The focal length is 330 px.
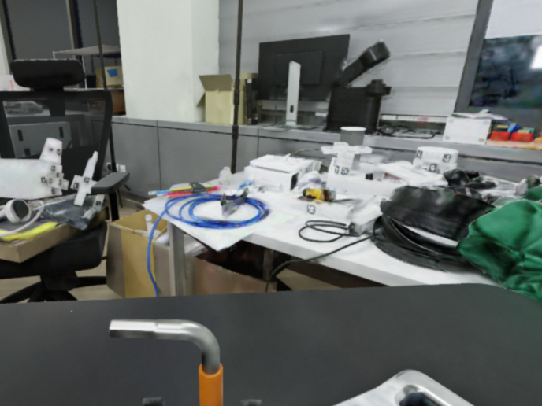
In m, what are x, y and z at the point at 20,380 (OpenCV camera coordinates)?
(-0.214, 0.153, 0.253)

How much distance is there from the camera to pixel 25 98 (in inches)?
51.72

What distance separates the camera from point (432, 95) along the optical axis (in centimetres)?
180.3

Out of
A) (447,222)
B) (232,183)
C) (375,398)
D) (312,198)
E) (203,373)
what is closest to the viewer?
(203,373)

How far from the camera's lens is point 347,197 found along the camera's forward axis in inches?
36.05

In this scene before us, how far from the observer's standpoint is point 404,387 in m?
0.274

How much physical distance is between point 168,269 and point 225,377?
88.7 cm

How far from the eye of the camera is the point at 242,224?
66.7 centimetres

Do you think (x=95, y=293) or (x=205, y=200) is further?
(x=95, y=293)

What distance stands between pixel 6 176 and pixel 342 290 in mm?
1337

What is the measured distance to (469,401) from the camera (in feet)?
0.967

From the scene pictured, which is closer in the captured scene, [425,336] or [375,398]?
[375,398]

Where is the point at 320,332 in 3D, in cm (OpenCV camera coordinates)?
(4.8, 13.4, 35.5)

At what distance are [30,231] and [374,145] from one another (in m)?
1.516

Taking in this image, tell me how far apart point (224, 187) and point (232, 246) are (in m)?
0.581

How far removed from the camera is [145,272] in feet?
3.855

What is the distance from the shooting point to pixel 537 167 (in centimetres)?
145.0
